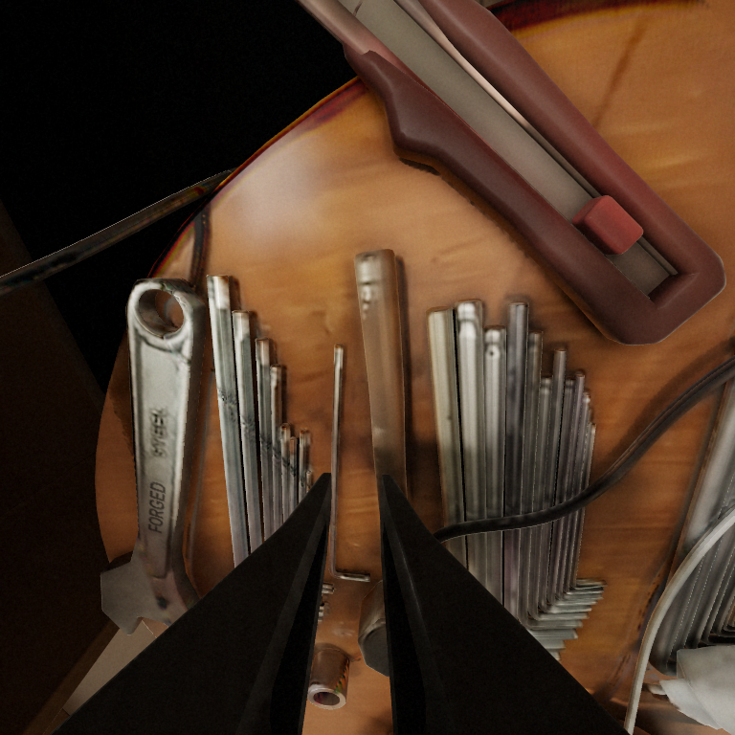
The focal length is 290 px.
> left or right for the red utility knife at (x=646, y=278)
right
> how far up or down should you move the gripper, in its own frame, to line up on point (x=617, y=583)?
9.5 cm down
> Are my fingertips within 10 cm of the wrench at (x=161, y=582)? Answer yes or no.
no
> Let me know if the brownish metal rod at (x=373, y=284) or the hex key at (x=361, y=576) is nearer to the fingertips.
the brownish metal rod
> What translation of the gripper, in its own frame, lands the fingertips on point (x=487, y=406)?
5.4 cm right, 1.7 cm up and 2.7 cm forward
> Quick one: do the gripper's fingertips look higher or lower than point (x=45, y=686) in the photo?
higher
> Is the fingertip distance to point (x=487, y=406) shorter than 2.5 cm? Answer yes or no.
no
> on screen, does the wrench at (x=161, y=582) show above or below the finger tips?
below
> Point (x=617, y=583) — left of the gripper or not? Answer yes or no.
no
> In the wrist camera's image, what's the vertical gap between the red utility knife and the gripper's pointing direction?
6.8 cm up
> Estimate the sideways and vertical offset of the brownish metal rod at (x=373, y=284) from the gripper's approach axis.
0.6 cm right and 6.7 cm up
